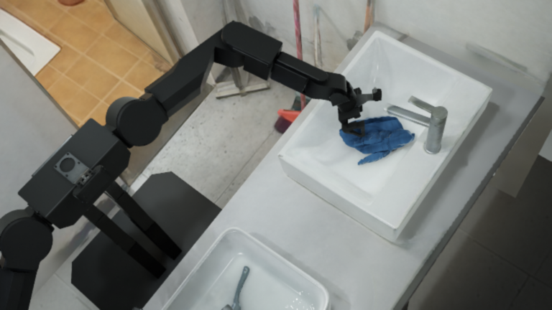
Q1. Could you estimate how far the long thin pole located at [315, 47] is from the camera in feet?
A1. Roughly 8.5 ft.

Q2. Answer this for the image: the blue cloth located at [383, 133] closer to the camera than the floor squeegee located at [236, 72]? Return a boolean.
A2. True

Q3. Compute the depth of the surface at [299, 87] in camera coordinates. Use feet.
A3. Somewhere near 5.8 ft.

Q4. depth from camera for the surface at [298, 13]
Use feet.
A4. About 7.5 ft from the camera.

Q5. Check which of the surface at [149, 224] and the surface at [379, 97] is farther from the camera.
A5. I'd go with the surface at [149, 224].

Q6. Looking at this photo, is the surface at [192, 192] farther from the camera than the sink tap located at [433, 143]? Return a boolean.
A6. True

Q7. Checking: how far is the surface at [394, 148] from my camera right now in feet?
A7. Around 6.3 ft.

